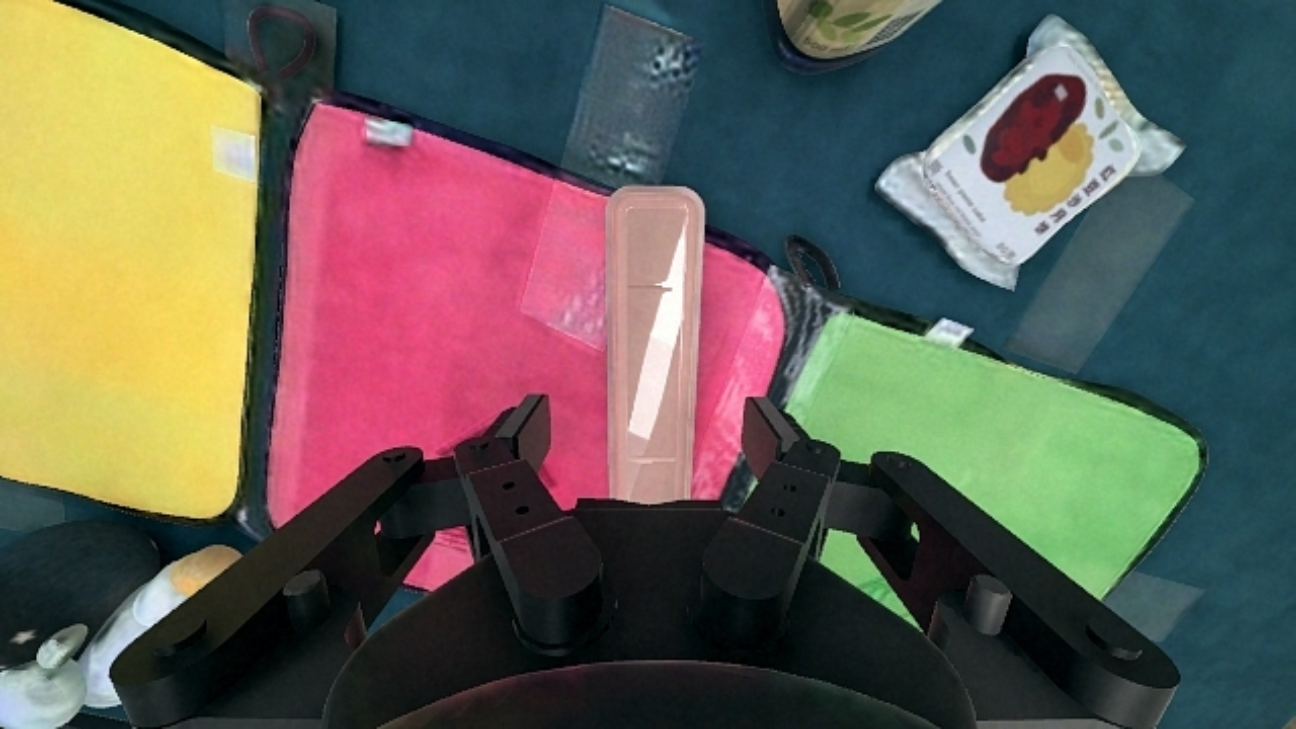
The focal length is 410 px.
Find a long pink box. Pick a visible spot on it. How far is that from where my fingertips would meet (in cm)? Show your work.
Where the fingertips would meet: pixel (646, 419), depth ~ 15.4 cm
Long pink box: pixel (663, 371), depth ~ 22.2 cm
Forward = object depth - fingertip depth = 22.2 - 15.4 = 6.8 cm
Right of the fingertips ~ 0.9 cm
Down from the fingertips ~ -1.6 cm
Distance = sqrt(forward**2 + right**2 + down**2) = sqrt(6.8**2 + 0.9**2 + (-1.6)**2) = 7.0 cm
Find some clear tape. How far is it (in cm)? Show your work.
Location: (628, 118)
Edge pixels: (581, 86), (682, 119)
Apparent span = sqrt((682 - 581)**2 + (119 - 86)**2) = 106 px
Actual span ~ 5.4 cm
Depth = focal length * actual span / apparent span = 410 * 5.4 / 106 = 20.9 cm
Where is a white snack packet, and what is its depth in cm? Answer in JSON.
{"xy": [1068, 134], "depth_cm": 20.0}
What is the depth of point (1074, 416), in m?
0.261
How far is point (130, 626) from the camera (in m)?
0.242
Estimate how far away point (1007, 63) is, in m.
0.208
